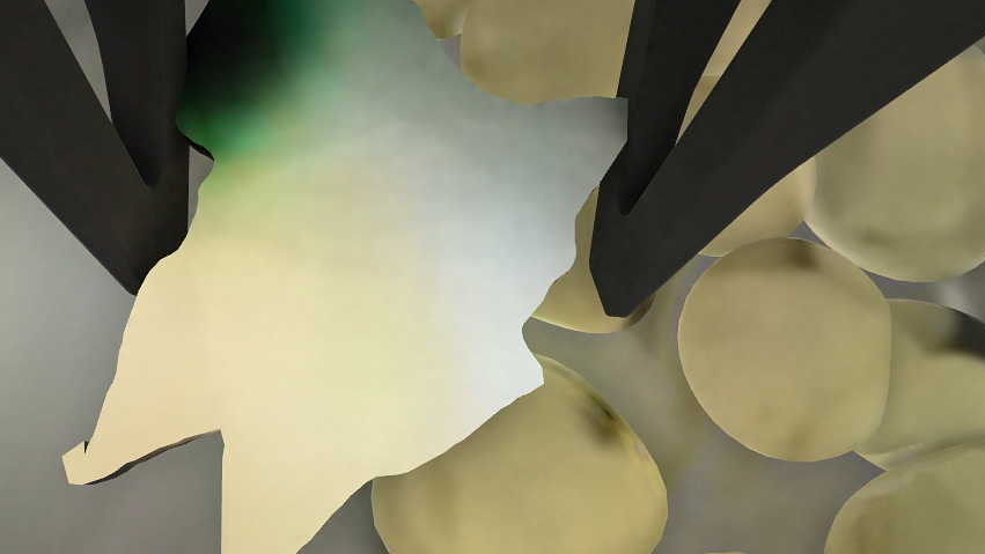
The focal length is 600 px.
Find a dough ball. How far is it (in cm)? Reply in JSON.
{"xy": [764, 325], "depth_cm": 10.8}
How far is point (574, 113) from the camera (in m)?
0.090
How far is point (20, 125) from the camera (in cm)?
5.7
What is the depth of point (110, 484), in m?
0.114
